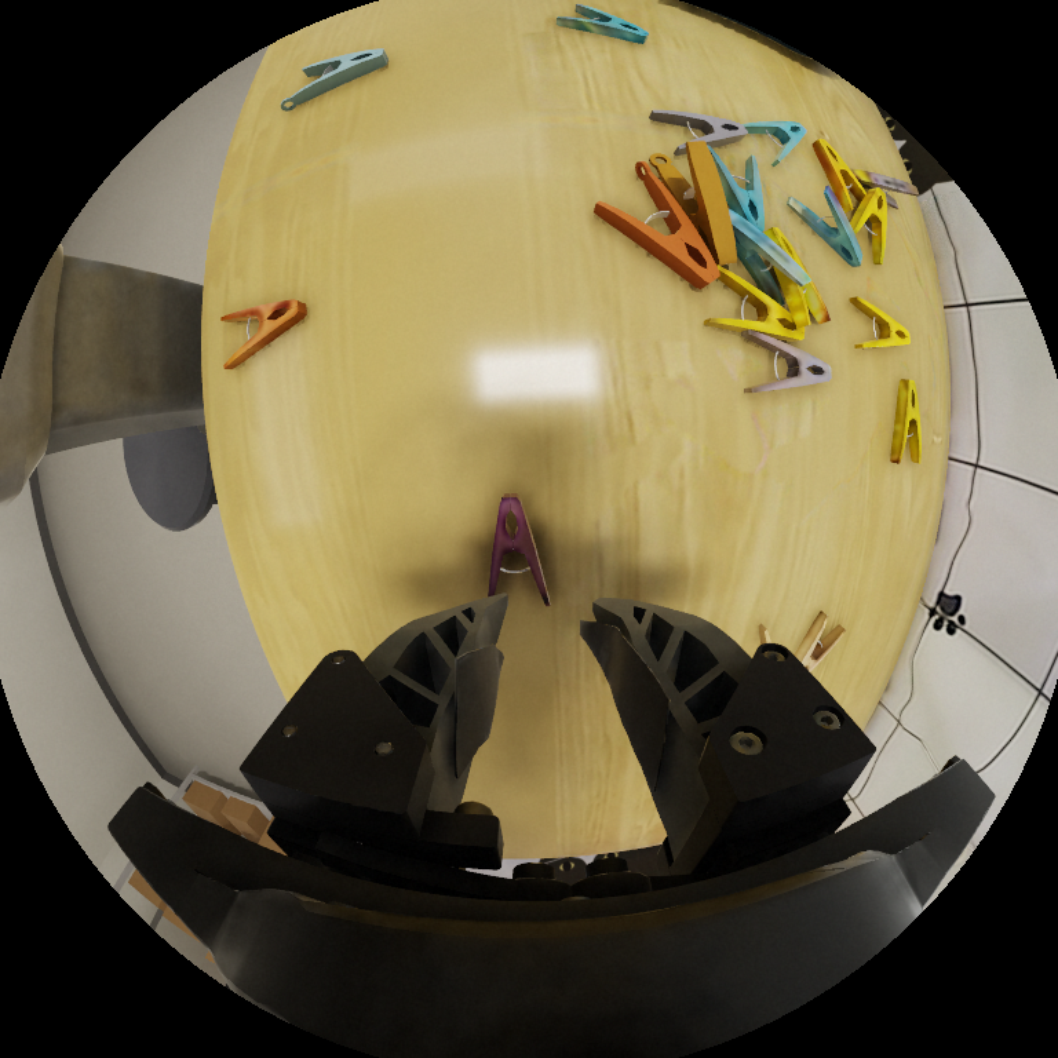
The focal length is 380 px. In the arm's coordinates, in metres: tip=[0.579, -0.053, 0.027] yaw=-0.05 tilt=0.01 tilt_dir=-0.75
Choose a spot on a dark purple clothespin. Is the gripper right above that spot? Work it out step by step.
Dark purple clothespin: pixel (528, 544)
Where the gripper would land: (543, 553)
Offset right in the image ≈ -0.006 m
Offset up in the image ≈ 0.009 m
Image right, in the arm's axes = (cos(yaw), sin(yaw)) = (cos(-0.05), sin(-0.05)) = (0.999, -0.050)
Image up, in the arm's axes = (-sin(yaw), cos(yaw)) = (0.050, 0.999)
Move = offset right × image right + offset up × image up = -0.006 × (0.999, -0.050) + 0.009 × (0.050, 0.999) = (-0.006, 0.009) m
Goal = tip + move = (0.579, -0.053) + (-0.006, 0.009) = (0.573, -0.044) m
Length of the move = √((-0.006)² + 0.009²) = 0.011 m
Lined up (within 0.02 m)? 0.011 < 0.02, so yes
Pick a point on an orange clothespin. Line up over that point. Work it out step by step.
Orange clothespin: pixel (689, 248)
Where the gripper would land: (543, 553)
Offset right in the image ≈ 0.067 m
Offset up in the image ≈ 0.145 m
Image right, in the arm's axes = (cos(yaw), sin(yaw)) = (cos(-0.05), sin(-0.05)) = (0.999, -0.050)
Image up, in the arm's axes = (-sin(yaw), cos(yaw)) = (0.050, 0.999)
Move = offset right × image right + offset up × image up = 0.067 × (0.999, -0.050) + 0.145 × (0.050, 0.999) = (0.074, 0.142) m
Goal = tip + move = (0.579, -0.053) + (0.074, 0.142) = (0.653, 0.089) m
Length of the move = √(0.074² + 0.142²) = 0.160 m
Already lined up (within 0.02 m)? 0.160 ≥ 0.02, so no
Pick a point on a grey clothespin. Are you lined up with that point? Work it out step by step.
Grey clothespin: pixel (795, 368)
Where the gripper would land: (543, 553)
Offset right in the image ≈ 0.125 m
Offset up in the image ≈ 0.095 m
Image right, in the arm's axes = (cos(yaw), sin(yaw)) = (cos(-0.05), sin(-0.05)) = (0.999, -0.050)
Image up, in the arm's axes = (-sin(yaw), cos(yaw)) = (0.050, 0.999)
Move = offset right × image right + offset up × image up = 0.125 × (0.999, -0.050) + 0.095 × (0.050, 0.999) = (0.130, 0.089) m
Goal = tip + move = (0.579, -0.053) + (0.130, 0.089) = (0.709, 0.036) m
Length of the move = √(0.130² + 0.089²) = 0.158 m
Lined up (within 0.02 m)? 0.158 ≥ 0.02, so no
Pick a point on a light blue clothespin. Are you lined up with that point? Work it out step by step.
Light blue clothespin: pixel (755, 245)
Where the gripper would land: (543, 553)
Offset right in the image ≈ 0.098 m
Offset up in the image ≈ 0.150 m
Image right, in the arm's axes = (cos(yaw), sin(yaw)) = (cos(-0.05), sin(-0.05)) = (0.999, -0.050)
Image up, in the arm's axes = (-sin(yaw), cos(yaw)) = (0.050, 0.999)
Move = offset right × image right + offset up × image up = 0.098 × (0.999, -0.050) + 0.150 × (0.050, 0.999) = (0.105, 0.145) m
Goal = tip + move = (0.579, -0.053) + (0.105, 0.145) = (0.684, 0.092) m
Length of the move = √(0.105² + 0.145²) = 0.179 m
Lined up (within 0.02 m)? 0.179 ≥ 0.02, so no
